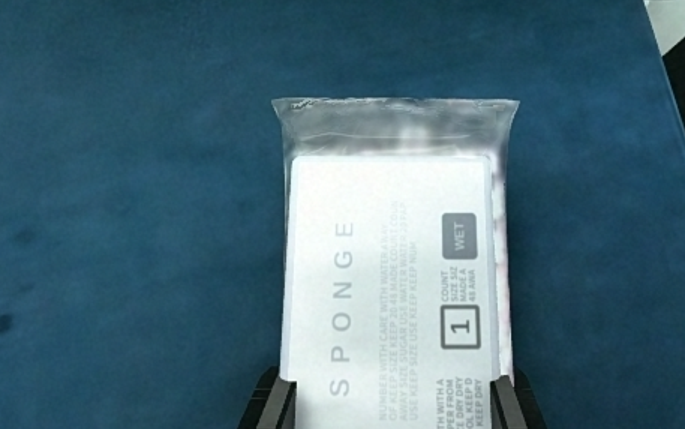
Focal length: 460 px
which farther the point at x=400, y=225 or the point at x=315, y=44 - The point at x=315, y=44
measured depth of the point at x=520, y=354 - 17 centimetres
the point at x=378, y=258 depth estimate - 15 centimetres
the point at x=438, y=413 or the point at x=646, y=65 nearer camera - The point at x=438, y=413
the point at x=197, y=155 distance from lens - 20 centimetres
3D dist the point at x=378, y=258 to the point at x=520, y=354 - 7 centimetres
